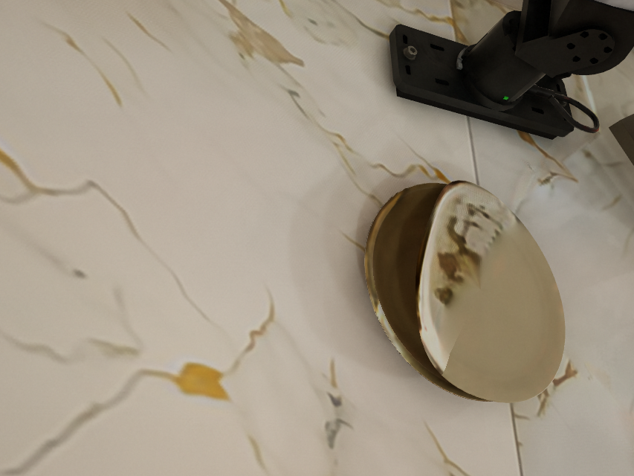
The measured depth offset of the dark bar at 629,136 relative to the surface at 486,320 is seven inches.
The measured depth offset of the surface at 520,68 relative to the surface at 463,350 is five inches.
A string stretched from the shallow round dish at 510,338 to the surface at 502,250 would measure three inches.
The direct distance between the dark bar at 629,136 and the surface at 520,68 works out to six inches.
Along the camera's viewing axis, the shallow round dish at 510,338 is eighteen inches out.
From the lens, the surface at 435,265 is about eighteen inches away.
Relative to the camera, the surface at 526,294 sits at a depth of nineteen inches.
